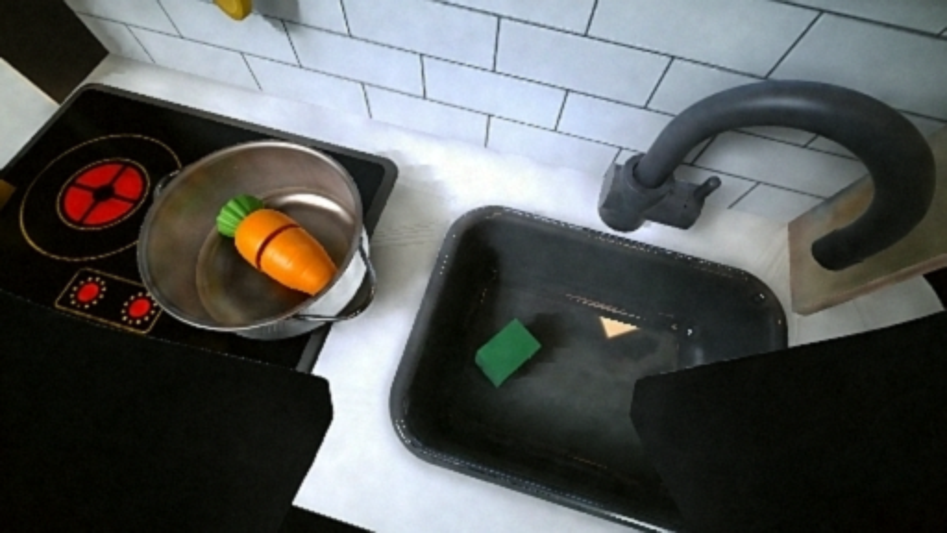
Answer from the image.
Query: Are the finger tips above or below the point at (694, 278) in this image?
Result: below
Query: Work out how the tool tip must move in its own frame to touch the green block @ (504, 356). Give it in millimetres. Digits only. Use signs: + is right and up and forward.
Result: +19, -97, +158
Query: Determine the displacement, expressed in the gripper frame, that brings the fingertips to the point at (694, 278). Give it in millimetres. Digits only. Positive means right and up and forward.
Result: +160, -51, +190
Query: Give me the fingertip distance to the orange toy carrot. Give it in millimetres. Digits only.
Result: 197
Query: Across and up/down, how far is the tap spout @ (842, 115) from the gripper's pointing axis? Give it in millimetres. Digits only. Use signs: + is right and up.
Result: +151, +63
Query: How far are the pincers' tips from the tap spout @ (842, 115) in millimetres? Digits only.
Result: 191
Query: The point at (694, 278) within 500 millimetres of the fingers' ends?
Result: yes
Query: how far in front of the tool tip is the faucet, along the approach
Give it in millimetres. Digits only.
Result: 183
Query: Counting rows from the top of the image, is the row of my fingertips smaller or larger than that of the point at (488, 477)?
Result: smaller
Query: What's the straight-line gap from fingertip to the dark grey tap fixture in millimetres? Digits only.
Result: 230
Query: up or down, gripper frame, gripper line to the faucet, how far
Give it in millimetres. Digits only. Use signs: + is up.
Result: +12
